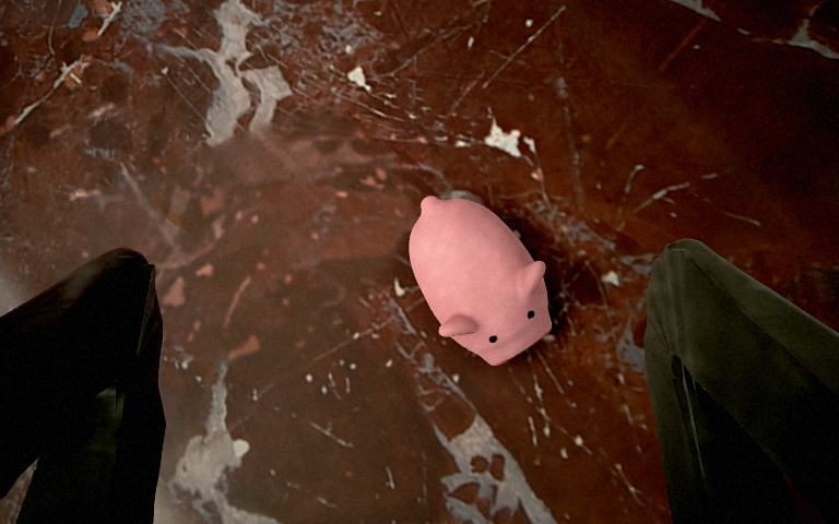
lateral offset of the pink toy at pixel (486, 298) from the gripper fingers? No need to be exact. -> right: 2 centimetres
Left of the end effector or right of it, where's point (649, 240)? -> right
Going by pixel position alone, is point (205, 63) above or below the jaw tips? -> above
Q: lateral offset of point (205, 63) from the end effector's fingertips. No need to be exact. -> left: 7 centimetres
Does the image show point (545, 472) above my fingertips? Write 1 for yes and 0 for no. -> 0
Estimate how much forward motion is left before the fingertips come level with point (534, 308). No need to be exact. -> 7 centimetres
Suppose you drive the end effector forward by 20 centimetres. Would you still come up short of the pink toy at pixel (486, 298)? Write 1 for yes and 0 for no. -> 0
